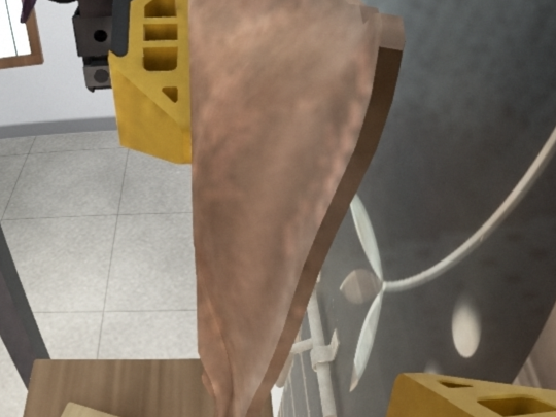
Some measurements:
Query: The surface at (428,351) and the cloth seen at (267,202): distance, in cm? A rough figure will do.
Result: approximately 35 centimetres
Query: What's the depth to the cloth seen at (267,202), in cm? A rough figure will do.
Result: approximately 4 centimetres
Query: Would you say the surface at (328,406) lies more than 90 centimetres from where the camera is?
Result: no
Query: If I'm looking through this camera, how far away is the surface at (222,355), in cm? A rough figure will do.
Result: approximately 7 centimetres
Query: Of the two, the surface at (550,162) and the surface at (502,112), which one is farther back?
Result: the surface at (502,112)
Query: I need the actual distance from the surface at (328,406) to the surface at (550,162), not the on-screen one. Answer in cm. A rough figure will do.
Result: approximately 45 centimetres
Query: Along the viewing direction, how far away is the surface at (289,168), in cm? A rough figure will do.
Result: approximately 4 centimetres
